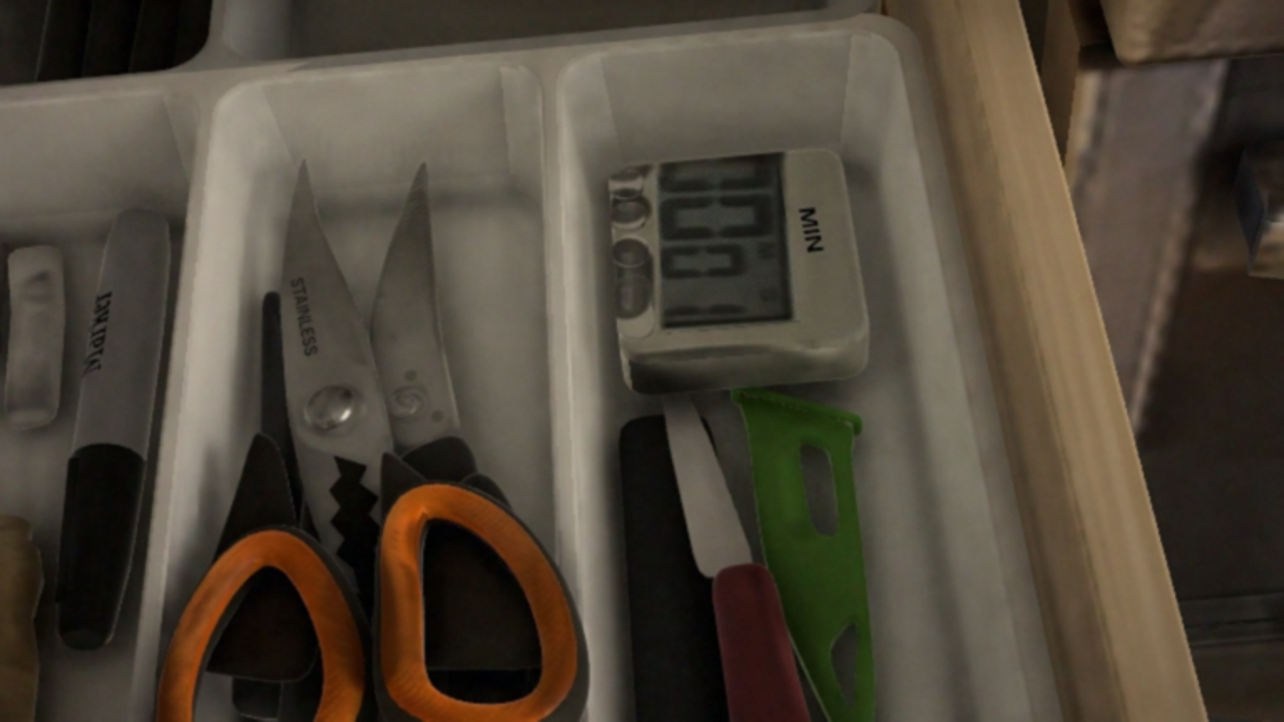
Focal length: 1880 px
- the white kitchen timer at pixel column 718, row 234 - width (millimetres): 63
- the light grey block at pixel column 42, row 383 width, estimated (millimetres): 14
- the marker at pixel column 126, row 268 width, estimated (millimetres): 19
- greater camera distance (the light grey block at pixel column 42, row 383, the red paring knife at pixel column 766, row 686): light grey block
- the orange handled scissors at pixel column 423, row 550 vs the marker at pixel column 126, row 268 nearer camera: orange handled scissors
